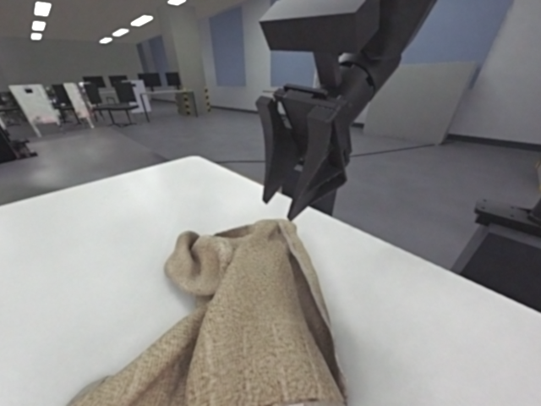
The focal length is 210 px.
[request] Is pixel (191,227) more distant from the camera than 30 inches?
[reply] no
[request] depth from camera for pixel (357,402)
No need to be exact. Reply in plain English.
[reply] I'd say 8 inches.
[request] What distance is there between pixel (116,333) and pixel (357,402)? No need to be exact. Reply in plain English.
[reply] Somewhere around 10 inches.
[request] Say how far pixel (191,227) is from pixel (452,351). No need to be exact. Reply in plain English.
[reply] My estimate is 16 inches.
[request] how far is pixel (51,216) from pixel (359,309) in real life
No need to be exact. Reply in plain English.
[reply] Around 25 inches, point to point.
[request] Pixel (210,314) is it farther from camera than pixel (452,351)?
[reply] no
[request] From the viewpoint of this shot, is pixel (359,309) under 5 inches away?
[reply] no
